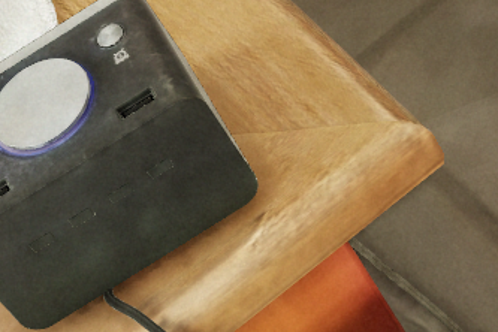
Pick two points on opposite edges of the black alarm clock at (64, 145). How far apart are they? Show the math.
Actual size ≈ 9.1 cm
Edges: (9, 56), (142, 268)
Size in the image = √((142 − 9)² + (268 − 56)²) = 250 px
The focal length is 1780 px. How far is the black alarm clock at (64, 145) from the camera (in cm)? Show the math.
Depth = focal length × actual size / size in the image = 1780 × 9.1 / 250 = 64.8 cm
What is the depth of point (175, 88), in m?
0.601
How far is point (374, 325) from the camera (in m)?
0.749
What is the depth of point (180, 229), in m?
0.635
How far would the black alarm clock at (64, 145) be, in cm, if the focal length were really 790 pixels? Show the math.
Depth = focal length × actual size / size in the image = 790 × 9.1 / 250 = 28.8 cm
